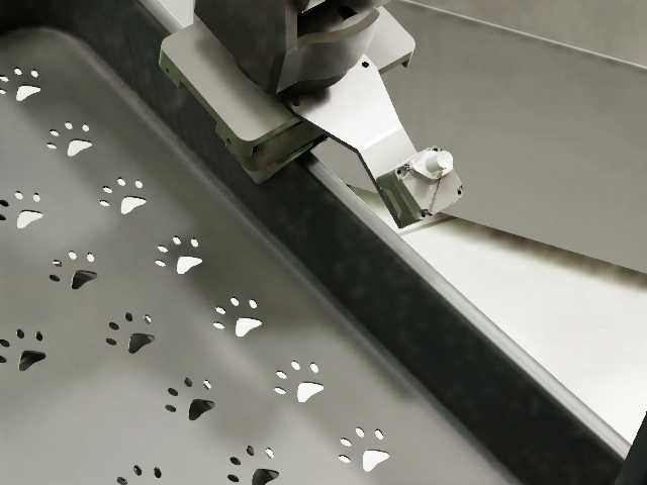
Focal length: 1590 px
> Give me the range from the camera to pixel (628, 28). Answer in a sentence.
The camera is 108.8 centimetres from pixel (628, 28).
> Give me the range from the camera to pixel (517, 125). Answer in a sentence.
The camera is 114.6 centimetres from pixel (517, 125).
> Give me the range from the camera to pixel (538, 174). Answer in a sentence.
The camera is 117.8 centimetres from pixel (538, 174).
